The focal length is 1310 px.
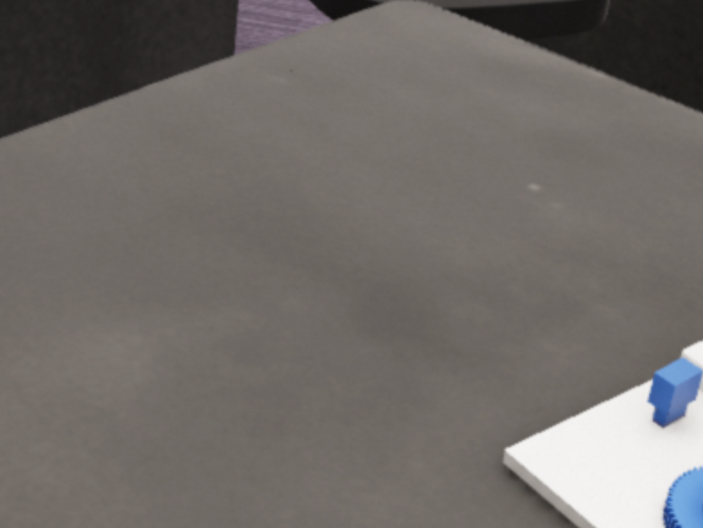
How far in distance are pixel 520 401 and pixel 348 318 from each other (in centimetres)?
10.0

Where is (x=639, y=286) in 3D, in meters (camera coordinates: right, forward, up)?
(0.159, 0.717, -0.012)

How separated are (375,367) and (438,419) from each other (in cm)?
4.6

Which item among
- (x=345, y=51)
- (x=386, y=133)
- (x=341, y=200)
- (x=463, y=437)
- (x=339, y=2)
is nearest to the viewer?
(x=463, y=437)

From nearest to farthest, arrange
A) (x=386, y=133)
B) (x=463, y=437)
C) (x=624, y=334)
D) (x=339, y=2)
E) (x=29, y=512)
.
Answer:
(x=29, y=512) < (x=463, y=437) < (x=624, y=334) < (x=386, y=133) < (x=339, y=2)

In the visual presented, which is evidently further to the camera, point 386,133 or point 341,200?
point 386,133

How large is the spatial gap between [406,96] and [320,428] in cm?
36.0

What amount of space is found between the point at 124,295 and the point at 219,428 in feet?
0.368

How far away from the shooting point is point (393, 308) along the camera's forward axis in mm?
678

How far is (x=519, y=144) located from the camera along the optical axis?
2.785ft

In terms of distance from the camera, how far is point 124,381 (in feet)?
1.996

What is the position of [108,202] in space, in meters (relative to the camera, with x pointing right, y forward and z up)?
(-0.137, 0.740, 0.035)

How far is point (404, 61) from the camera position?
94.3cm

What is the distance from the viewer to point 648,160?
0.847m

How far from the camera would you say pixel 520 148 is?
2.772 ft

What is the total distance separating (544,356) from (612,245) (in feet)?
0.412

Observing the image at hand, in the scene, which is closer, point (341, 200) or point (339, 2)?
point (341, 200)

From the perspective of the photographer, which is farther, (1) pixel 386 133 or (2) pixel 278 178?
(1) pixel 386 133

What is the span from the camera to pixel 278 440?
0.584m

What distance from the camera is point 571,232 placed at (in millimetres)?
760

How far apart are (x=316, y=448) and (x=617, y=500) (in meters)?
0.132

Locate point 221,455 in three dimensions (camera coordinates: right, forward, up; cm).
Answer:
(-5.6, 57.2, -8.2)

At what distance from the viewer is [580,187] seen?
807 mm
